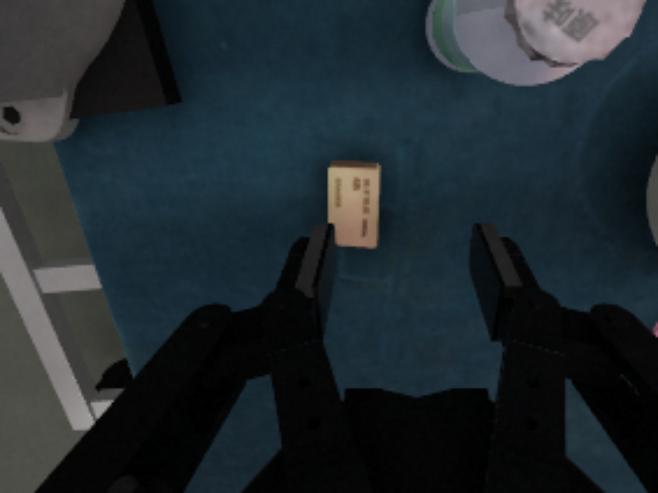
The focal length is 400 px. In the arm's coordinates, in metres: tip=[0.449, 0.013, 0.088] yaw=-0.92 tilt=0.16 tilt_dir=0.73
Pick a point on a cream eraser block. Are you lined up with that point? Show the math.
Cream eraser block: at (342, 196)
Going straight down, the gripper lands at: (400, 194)
Offset right in the image ≈ -0.028 m
Offset up in the image ≈ 0.003 m
Image right, in the arm's axes = (cos(yaw), sin(yaw)) = (cos(-0.92), sin(-0.92)) = (0.606, -0.796)
Image up, in the arm's axes = (-sin(yaw), cos(yaw)) = (0.796, 0.606)
Move = offset right * image right + offset up * image up = -0.028 * (0.606, -0.796) + 0.003 * (0.796, 0.606) = (-0.015, 0.024) m
New position = tip + move = (0.449, 0.013) + (-0.015, 0.024) = (0.434, 0.037) m
Distance to move = sqrt((-0.015)^2 + 0.024^2) = 0.028 m
Lined up (within 0.02 m)? 0.028 >= 0.02, so no
